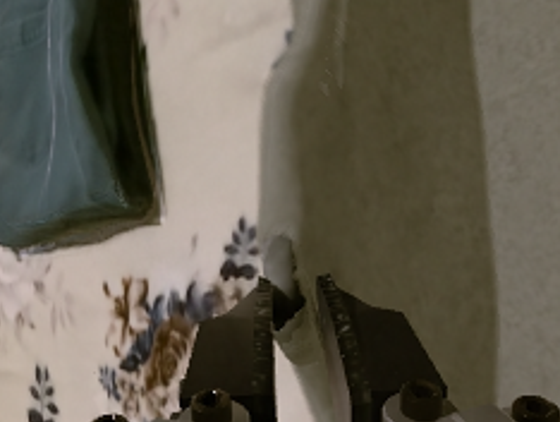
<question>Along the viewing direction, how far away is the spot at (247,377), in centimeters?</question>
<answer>7.9 centimeters</answer>
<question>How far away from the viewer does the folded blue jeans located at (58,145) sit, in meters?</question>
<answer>0.431 meters</answer>
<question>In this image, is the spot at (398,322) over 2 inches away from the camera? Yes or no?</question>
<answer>yes</answer>
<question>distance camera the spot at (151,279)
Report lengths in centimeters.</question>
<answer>43.5 centimeters</answer>
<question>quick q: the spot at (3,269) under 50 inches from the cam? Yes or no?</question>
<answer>yes</answer>
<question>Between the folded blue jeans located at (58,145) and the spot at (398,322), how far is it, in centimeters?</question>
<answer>40.1 centimeters</answer>
